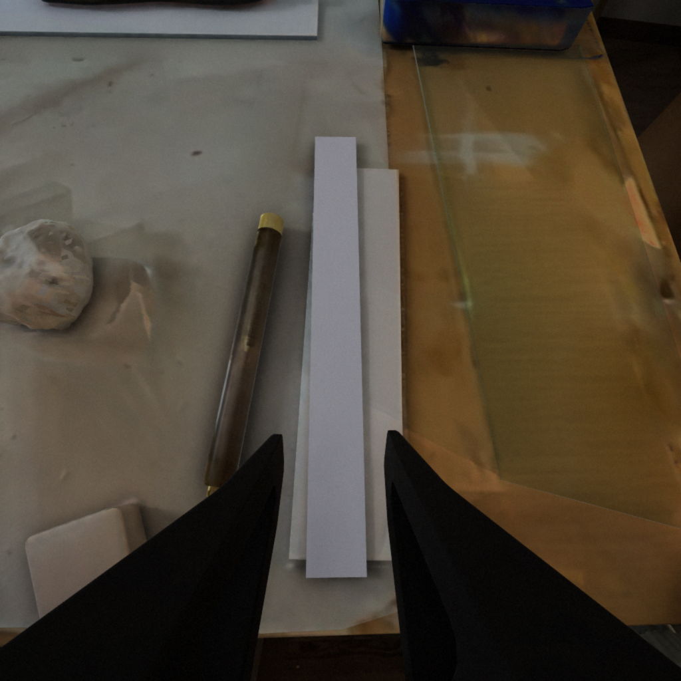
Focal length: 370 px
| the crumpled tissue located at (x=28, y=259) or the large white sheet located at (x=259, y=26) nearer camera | the crumpled tissue |
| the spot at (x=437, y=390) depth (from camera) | 17.0 cm |
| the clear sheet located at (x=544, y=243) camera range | 19.4 cm |
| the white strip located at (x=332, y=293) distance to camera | 18.0 cm |
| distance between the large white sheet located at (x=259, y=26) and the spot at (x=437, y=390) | 26.1 cm |
